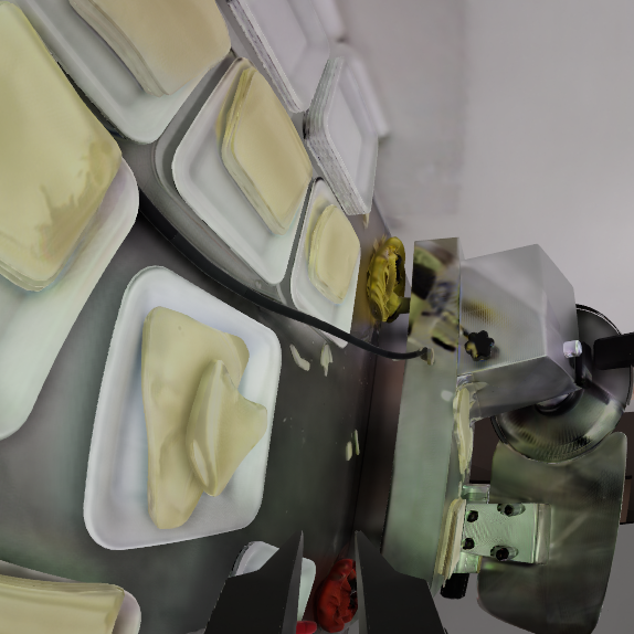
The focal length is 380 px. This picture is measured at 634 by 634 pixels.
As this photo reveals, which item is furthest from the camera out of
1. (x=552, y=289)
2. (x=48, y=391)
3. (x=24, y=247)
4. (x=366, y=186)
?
(x=552, y=289)

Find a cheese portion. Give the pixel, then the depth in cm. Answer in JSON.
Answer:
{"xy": [272, 183], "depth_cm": 28.5}

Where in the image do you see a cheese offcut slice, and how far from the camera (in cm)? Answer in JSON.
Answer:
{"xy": [179, 371], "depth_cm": 20.8}

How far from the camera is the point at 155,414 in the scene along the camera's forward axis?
0.19 meters

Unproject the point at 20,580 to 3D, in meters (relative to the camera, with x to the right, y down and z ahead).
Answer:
(-0.122, 0.111, 0.098)

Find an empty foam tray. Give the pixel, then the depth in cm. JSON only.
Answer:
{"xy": [357, 143], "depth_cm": 45.0}

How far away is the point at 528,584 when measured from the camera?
0.47m

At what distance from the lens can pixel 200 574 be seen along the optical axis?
8.88 inches

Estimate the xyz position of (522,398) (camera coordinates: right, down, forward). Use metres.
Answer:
(0.334, 0.139, 0.557)

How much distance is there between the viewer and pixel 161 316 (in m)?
0.20

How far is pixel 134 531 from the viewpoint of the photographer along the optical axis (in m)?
0.16

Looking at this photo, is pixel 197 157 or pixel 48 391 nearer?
pixel 48 391

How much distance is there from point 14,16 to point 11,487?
0.20 meters

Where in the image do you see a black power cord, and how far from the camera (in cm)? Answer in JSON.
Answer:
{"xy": [268, 305], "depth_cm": 28.8}

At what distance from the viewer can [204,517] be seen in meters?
0.22

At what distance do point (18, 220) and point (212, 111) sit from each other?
0.15 meters

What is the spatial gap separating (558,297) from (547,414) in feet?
0.68

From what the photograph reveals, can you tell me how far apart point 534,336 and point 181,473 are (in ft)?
1.54

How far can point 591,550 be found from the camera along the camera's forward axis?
0.41 metres

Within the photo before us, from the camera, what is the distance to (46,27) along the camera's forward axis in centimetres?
10.6

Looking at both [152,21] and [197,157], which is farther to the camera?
[197,157]
